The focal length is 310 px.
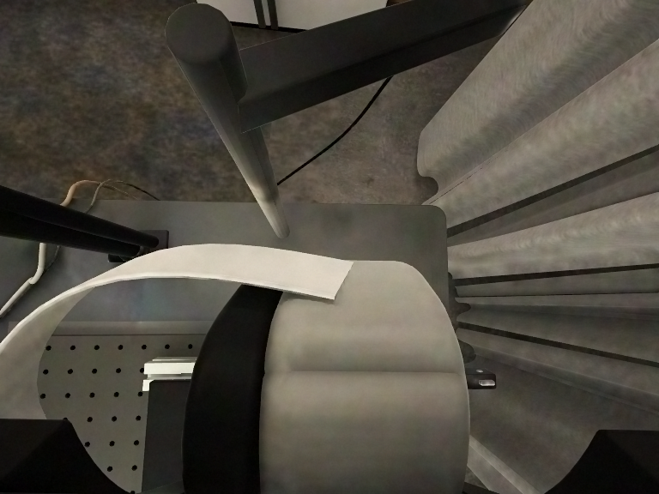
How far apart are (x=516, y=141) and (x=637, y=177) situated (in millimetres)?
293

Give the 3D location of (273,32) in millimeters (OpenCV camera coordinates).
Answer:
(-279, -1068, 1516)

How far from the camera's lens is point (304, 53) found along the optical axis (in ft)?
0.362

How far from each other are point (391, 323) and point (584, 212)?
2.313 feet

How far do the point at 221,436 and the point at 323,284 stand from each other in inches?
1.77

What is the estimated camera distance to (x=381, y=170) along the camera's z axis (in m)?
1.460

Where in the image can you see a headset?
[347,383]

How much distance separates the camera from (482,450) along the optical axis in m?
0.908

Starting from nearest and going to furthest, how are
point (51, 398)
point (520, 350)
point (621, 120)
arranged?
point (51, 398), point (621, 120), point (520, 350)

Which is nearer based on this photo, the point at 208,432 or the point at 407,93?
the point at 208,432

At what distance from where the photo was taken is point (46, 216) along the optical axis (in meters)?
0.212

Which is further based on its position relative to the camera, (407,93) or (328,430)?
(407,93)

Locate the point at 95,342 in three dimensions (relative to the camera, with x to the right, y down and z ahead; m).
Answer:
(-0.263, 0.108, 0.343)

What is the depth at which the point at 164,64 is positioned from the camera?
1.453 meters

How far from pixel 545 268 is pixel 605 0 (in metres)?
0.617

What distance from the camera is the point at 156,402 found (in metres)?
0.307

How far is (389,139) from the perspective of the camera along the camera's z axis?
1484 mm

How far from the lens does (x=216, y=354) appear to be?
80mm
